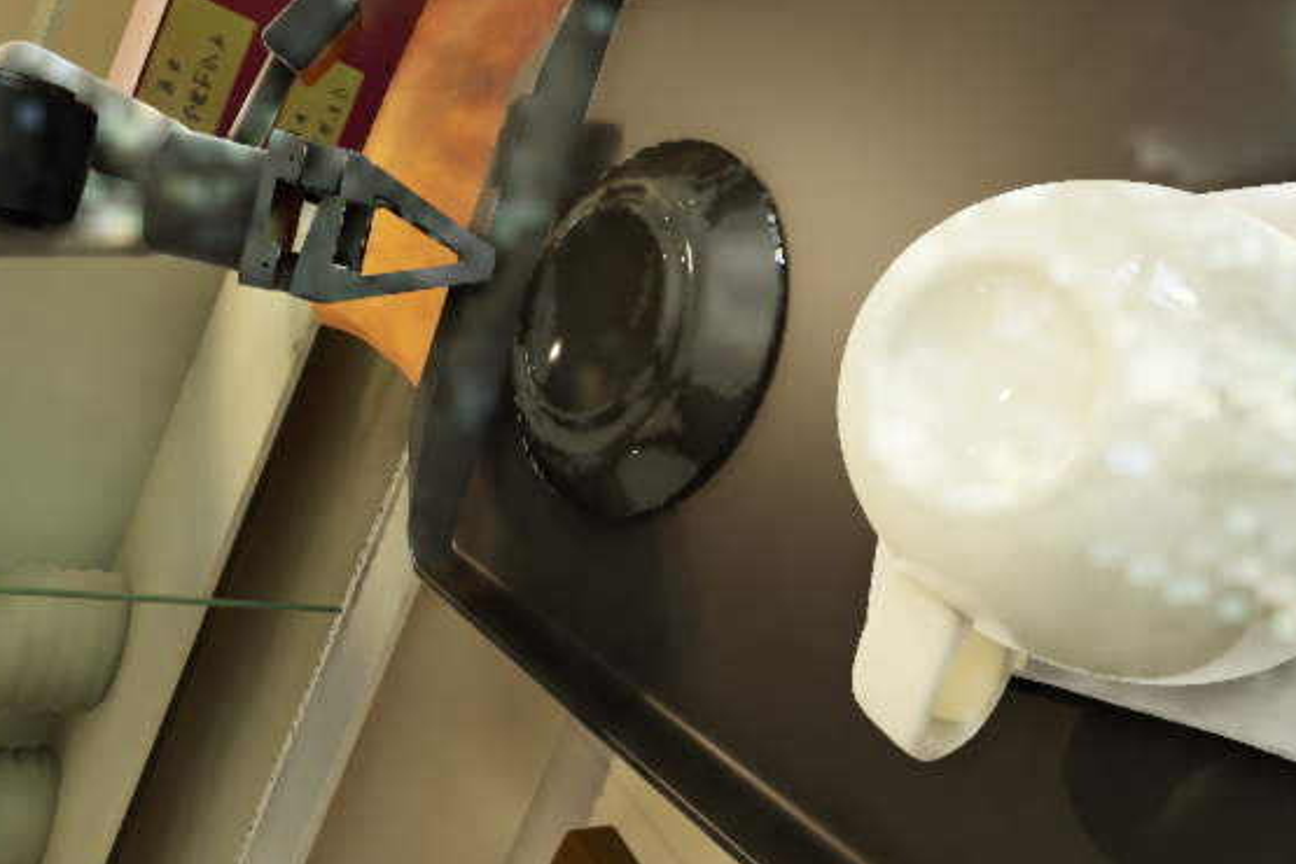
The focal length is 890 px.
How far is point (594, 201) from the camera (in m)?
0.365
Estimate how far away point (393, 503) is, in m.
1.183
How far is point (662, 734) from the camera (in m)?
0.282
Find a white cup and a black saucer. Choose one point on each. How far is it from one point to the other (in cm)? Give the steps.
White cup: pixel (1014, 358), depth ≈ 15.3 cm
Black saucer: pixel (666, 386), depth ≈ 30.5 cm
Difference across the image ≈ 5.9 cm
Depth difference = 30.5 − 15.3 = 15.2 cm
Distance = √(difference across the image² + depth difference²) = √(5.9² + 15.2²) = 16.3 cm
